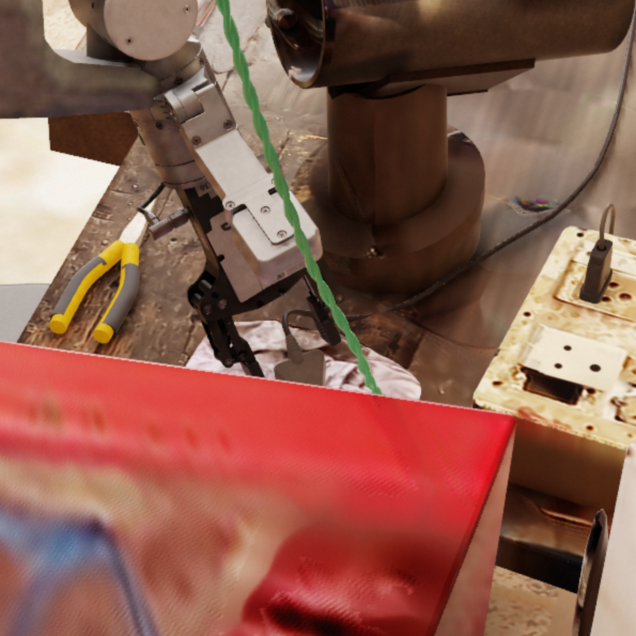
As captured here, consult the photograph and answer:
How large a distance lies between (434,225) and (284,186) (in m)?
0.737

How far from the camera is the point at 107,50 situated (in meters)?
1.279

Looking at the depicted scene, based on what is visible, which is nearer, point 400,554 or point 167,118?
point 400,554

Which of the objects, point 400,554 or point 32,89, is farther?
point 32,89

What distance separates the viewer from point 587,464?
134.6cm

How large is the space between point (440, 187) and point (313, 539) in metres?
0.804

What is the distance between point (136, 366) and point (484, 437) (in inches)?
5.36

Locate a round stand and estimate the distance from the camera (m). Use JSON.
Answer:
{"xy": [387, 177], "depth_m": 1.496}

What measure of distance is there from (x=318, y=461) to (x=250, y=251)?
463 millimetres

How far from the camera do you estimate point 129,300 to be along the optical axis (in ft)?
4.905

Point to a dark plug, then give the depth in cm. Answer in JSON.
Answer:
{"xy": [598, 262], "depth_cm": 140.8}

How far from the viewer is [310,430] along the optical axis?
2.598 feet

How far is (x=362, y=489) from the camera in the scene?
76.9 centimetres

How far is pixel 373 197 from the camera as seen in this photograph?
150.8 cm

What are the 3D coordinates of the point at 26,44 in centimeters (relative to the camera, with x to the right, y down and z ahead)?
(-16.8, -15.7, 123.1)

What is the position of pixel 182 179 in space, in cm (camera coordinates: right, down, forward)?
(-8.3, -8.5, 131.5)

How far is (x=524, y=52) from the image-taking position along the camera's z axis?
1.456 meters

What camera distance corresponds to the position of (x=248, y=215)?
124.4cm

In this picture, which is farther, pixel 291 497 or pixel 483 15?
pixel 483 15
